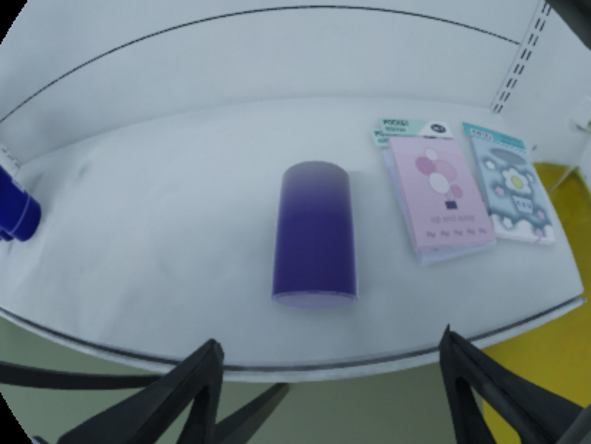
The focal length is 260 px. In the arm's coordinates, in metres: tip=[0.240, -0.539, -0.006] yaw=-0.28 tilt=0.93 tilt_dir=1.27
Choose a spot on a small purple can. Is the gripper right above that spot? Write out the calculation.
Small purple can: pixel (313, 216)
Going straight down, the gripper lands at: (327, 351)
Offset right in the image: about -0.009 m
Offset up in the image: about 0.073 m
Image right, in the arm's axes = (cos(yaw), sin(yaw)) = (cos(-0.28), sin(-0.28)) = (0.961, -0.276)
Image up, in the arm's axes = (-sin(yaw), cos(yaw)) = (0.276, 0.961)
Move = offset right * image right + offset up * image up = -0.009 * (0.961, -0.276) + 0.073 * (0.276, 0.961) = (0.011, 0.073) m
New position = tip + move = (0.240, -0.539) + (0.011, 0.073) = (0.251, -0.466) m
Distance to move = sqrt(0.011^2 + 0.073^2) = 0.074 m
Lined up (within 0.02 m)? 0.074 >= 0.02, so no
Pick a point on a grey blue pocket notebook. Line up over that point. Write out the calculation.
Grey blue pocket notebook: pixel (520, 217)
Going straight down, the gripper lands at: (327, 351)
Offset right in the image: about 0.184 m
Offset up in the image: about 0.098 m
Image right, in the arm's axes = (cos(yaw), sin(yaw)) = (cos(-0.28), sin(-0.28)) = (0.961, -0.276)
Image up, in the arm's axes = (-sin(yaw), cos(yaw)) = (0.276, 0.961)
Move = offset right * image right + offset up * image up = 0.184 * (0.961, -0.276) + 0.098 * (0.276, 0.961) = (0.204, 0.043) m
New position = tip + move = (0.240, -0.539) + (0.204, 0.043) = (0.444, -0.496) m
Distance to move = sqrt(0.204^2 + 0.043^2) = 0.208 m
Lined up before the move (within 0.02 m)? 0.208 >= 0.02, so no
